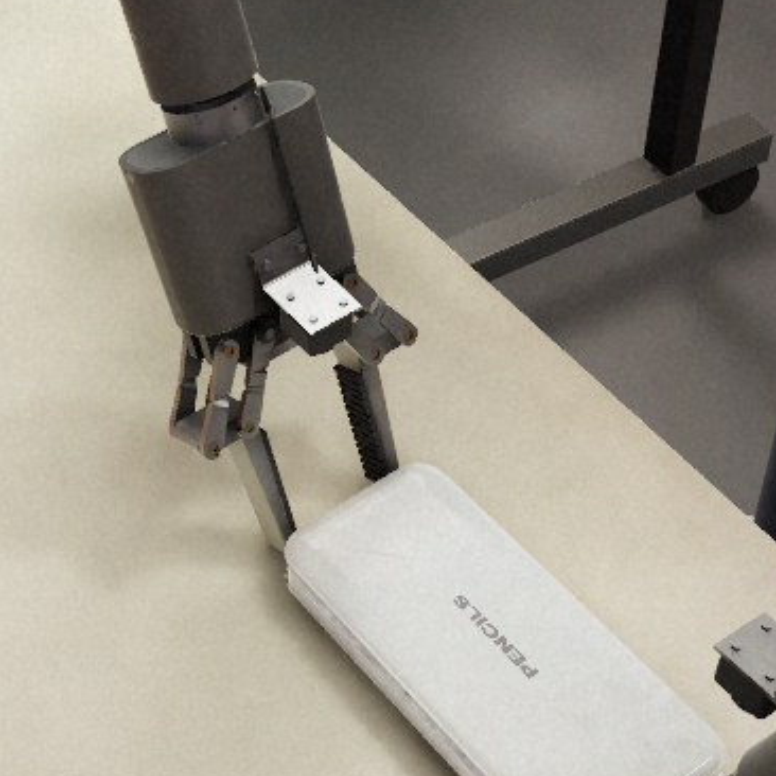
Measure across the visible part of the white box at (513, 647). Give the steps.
Real span ≈ 9.0 cm
Edges: (426, 739), (568, 591)
Span in the image = √((568 - 426)² + (739 - 591)²) = 205 px
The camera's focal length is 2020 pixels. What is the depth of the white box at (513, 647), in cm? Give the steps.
Depth = focal length · real span / span in the image = 2020 · 9.0 / 205 = 88.7 cm
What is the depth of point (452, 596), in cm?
87.5
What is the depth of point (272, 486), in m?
0.90
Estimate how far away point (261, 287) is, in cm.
86.2
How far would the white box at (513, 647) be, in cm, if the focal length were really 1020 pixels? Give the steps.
Depth = focal length · real span / span in the image = 1020 · 9.0 / 205 = 44.8 cm
